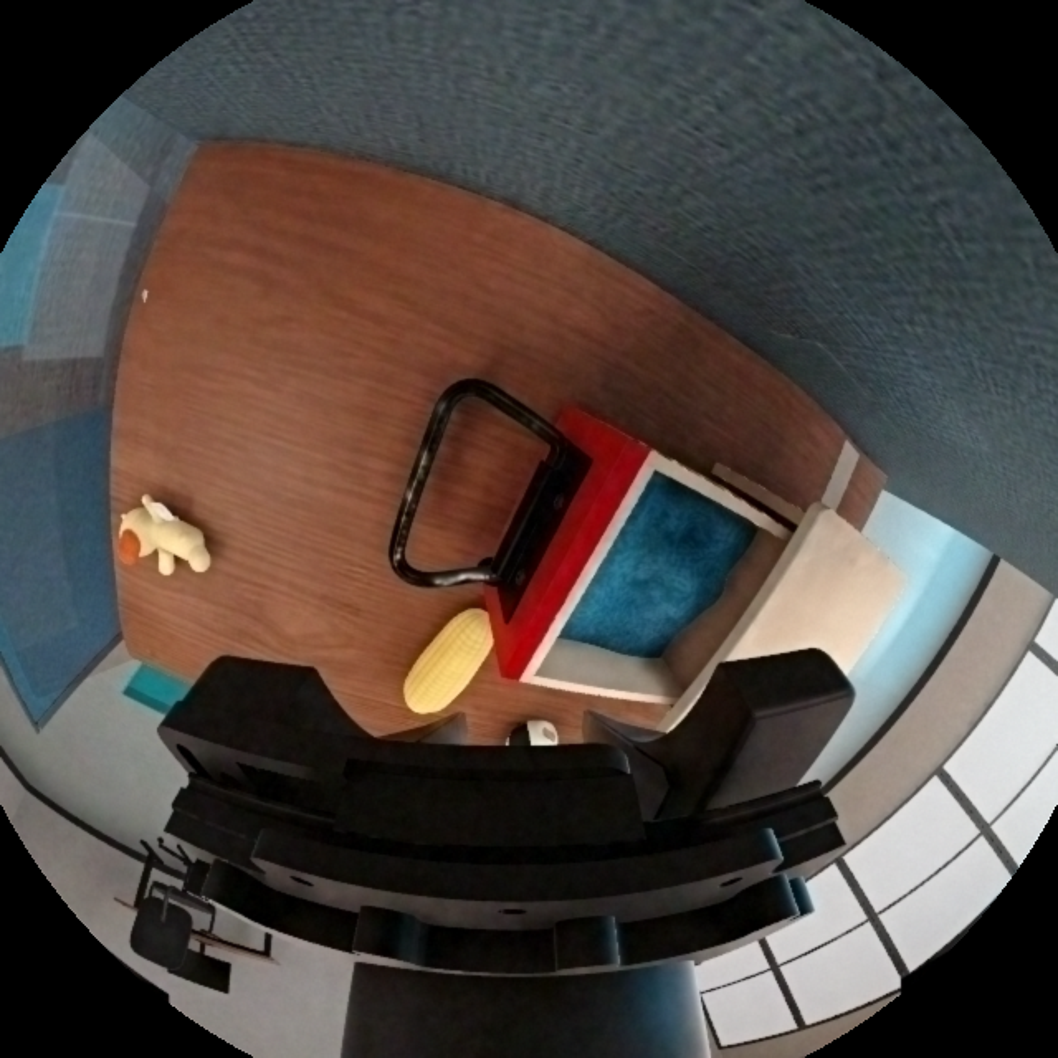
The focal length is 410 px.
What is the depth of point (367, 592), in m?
0.242
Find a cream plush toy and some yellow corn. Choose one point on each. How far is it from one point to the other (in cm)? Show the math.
Cream plush toy: pixel (174, 538), depth ≈ 18.3 cm
Yellow corn: pixel (458, 655), depth ≈ 23.5 cm
Difference in the image plane ≈ 18.6 cm
Depth difference = 23.5 − 18.3 = 5.2 cm
Distance = √(difference in the image plane² + depth difference²) = √(18.6² + 5.2²) = 19.3 cm
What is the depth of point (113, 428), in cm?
16.1
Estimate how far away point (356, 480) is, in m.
0.212
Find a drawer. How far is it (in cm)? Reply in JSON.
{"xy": [564, 539], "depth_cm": 16.0}
